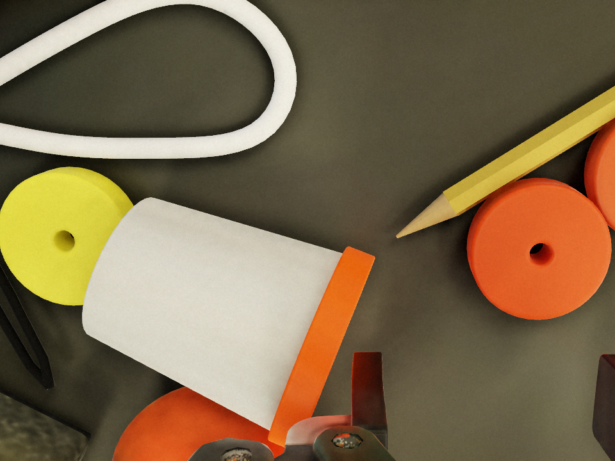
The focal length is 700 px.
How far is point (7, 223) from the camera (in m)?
0.176
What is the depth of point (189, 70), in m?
0.174
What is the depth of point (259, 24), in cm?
16.5
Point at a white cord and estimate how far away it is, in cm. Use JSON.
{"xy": [83, 22], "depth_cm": 16.7}
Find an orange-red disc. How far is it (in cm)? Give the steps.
Position in the image: (565, 238)
Edges: (477, 285), (600, 211)
Span in the image = √((600 - 477)² + (285 - 211)²) = 144 px
Real span ≈ 3.4 cm
Depth = focal length · real span / span in the image = 700 · 3.4 / 144 = 16.5 cm
